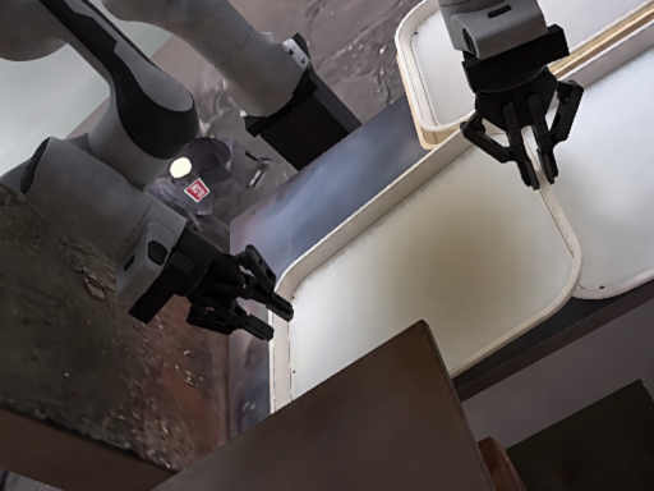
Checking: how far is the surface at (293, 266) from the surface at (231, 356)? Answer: 0.165 m.
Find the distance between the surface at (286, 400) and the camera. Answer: 0.918 m.
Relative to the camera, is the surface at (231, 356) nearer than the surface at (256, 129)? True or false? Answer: True.
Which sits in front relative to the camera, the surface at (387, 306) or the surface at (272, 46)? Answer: The surface at (387, 306).
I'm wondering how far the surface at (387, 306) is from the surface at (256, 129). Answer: 0.688 m.
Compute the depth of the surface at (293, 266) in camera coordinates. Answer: 1.054 m.
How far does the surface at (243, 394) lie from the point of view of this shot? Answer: 0.999 m.
